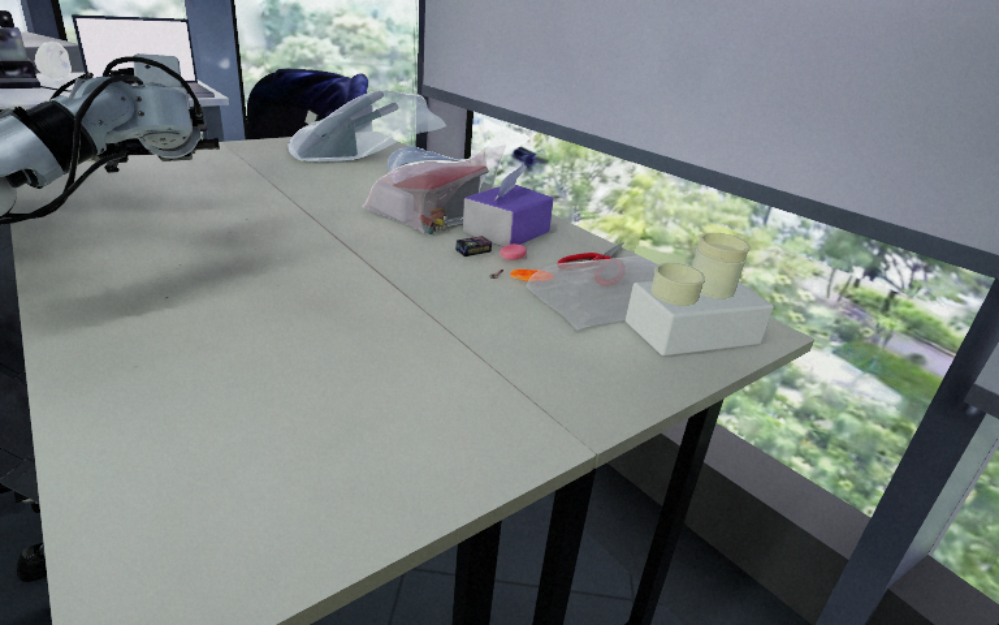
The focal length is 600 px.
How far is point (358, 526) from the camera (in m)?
0.459
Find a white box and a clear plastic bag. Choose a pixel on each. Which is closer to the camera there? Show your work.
White box: at (691, 332), depth ≈ 70.6 cm
Clear plastic bag: at (403, 112), depth ≈ 136.4 cm
Comparison: 70.6 < 136.4
Answer: white box
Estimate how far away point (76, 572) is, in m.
0.406
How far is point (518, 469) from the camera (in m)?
0.528
